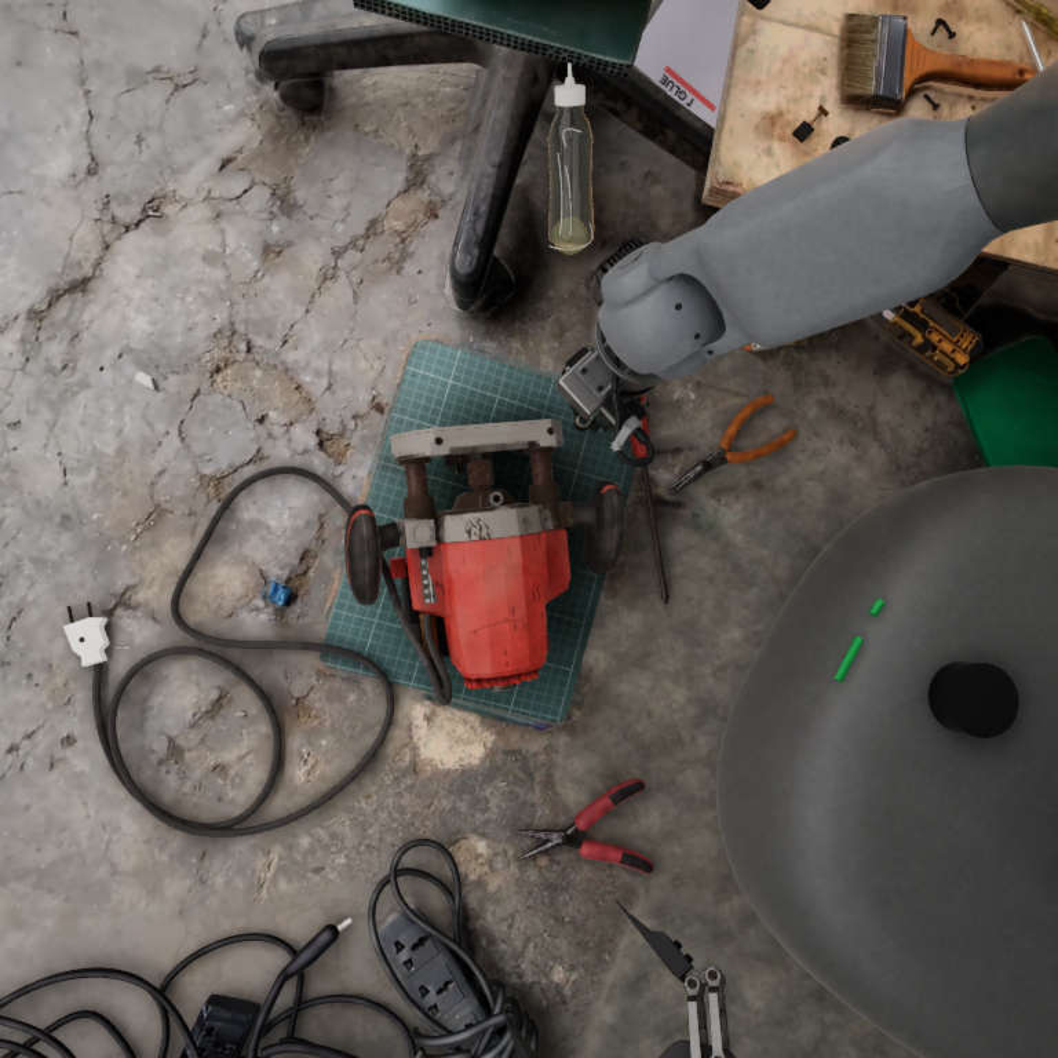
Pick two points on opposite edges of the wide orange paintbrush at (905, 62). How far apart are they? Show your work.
Real span: about 18.8 cm
Endpoints: (840, 61), (1027, 65)
Span in the image = sqrt((1027 - 840)^2 + (65 - 61)^2) = 187 px
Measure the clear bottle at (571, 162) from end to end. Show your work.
Real span: about 15.3 cm
Endpoints: (571, 106), (571, 254)
Span in the image = 254 - 106 = 148 px
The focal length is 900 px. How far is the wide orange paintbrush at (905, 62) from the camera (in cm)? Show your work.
Depth = focal length * real span / span in the image = 900 * 18.8 / 187 = 90.5 cm
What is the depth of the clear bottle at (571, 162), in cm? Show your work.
Depth = focal length * real span / span in the image = 900 * 15.3 / 148 = 93.0 cm
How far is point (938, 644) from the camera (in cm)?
76.1
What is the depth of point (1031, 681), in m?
0.76
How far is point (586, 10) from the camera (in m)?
0.67
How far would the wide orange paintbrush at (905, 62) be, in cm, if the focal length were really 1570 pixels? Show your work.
Depth = focal length * real span / span in the image = 1570 * 18.8 / 187 = 157.8 cm
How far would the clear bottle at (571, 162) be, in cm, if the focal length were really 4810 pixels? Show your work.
Depth = focal length * real span / span in the image = 4810 * 15.3 / 148 = 497.2 cm
